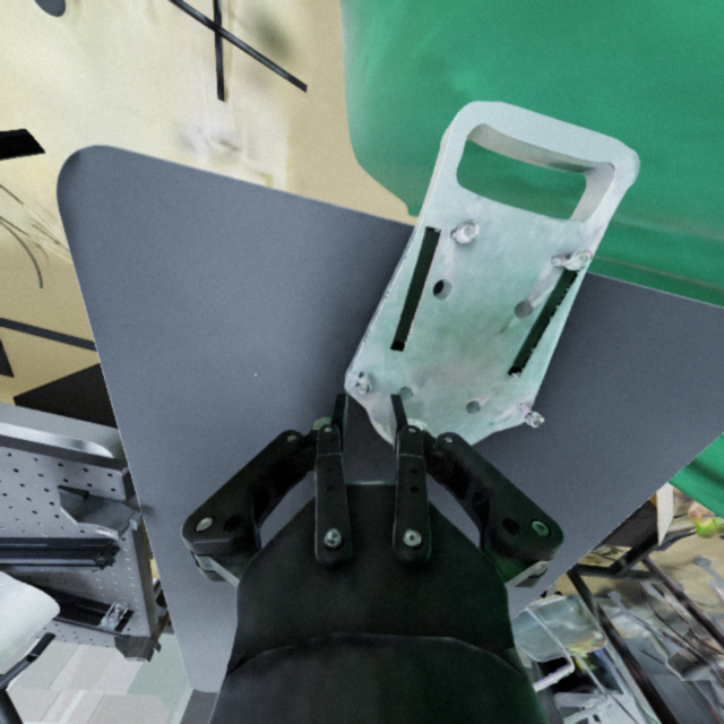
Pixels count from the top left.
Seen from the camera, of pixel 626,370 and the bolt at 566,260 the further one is pixel 626,370.
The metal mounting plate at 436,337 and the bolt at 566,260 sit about 9.9 centimetres from each other.
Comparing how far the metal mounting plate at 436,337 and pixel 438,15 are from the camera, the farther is pixel 438,15.
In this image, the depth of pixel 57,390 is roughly 77.4 centimetres.
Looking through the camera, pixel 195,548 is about 7.8 centimetres away.
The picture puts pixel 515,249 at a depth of 17.0 centimetres.
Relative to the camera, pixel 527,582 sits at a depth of 8.4 centimetres.
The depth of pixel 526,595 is 43.1 centimetres.
